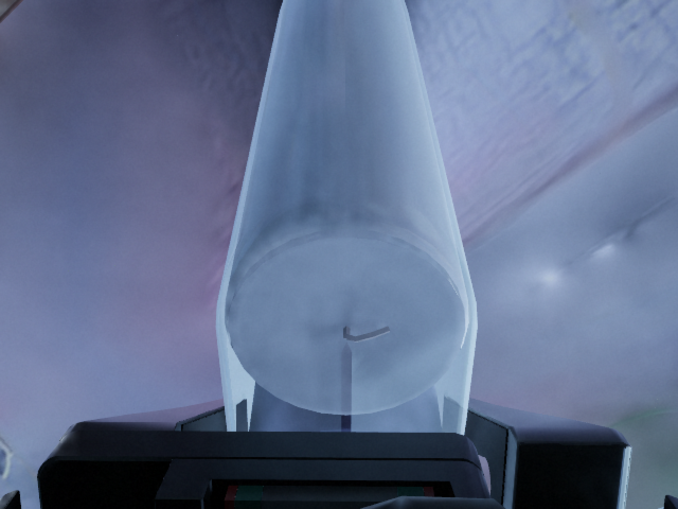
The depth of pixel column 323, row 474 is 0.115 m.
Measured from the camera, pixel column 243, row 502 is 0.110 m away.
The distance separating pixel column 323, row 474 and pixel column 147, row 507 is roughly 0.029 m.
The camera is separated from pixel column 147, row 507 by 0.122 m.
